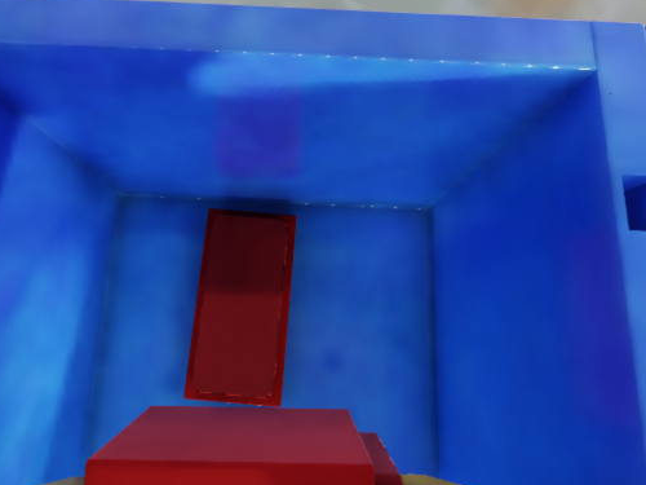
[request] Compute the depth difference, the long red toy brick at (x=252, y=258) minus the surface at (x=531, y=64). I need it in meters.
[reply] 0.077 metres
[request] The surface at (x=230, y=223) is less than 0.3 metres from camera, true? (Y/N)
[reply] Y
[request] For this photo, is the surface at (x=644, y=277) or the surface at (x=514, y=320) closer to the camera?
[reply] The surface at (x=644, y=277)
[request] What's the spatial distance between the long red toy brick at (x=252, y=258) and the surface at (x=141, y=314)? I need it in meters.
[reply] 0.053 metres
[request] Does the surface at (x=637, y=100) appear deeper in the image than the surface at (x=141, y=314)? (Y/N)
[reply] N
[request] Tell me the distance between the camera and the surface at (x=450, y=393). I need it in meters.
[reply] 0.179 metres
